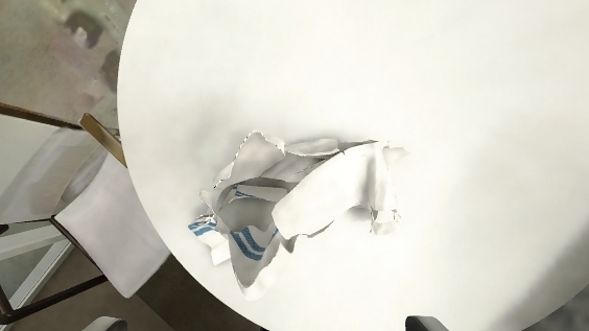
Seen from the camera, the white cloth @ (360,179) lies at a depth of 241 millimeters.
The gripper's vertical error to the spot at (335,127), expressed in its own frame, is 117 millimeters up.
Measured left/right from the fingertips, the white cloth @ (360,179) sits 103 millimeters right.
Distance from the fingertips to the spot at (450,260): 373 millimeters.
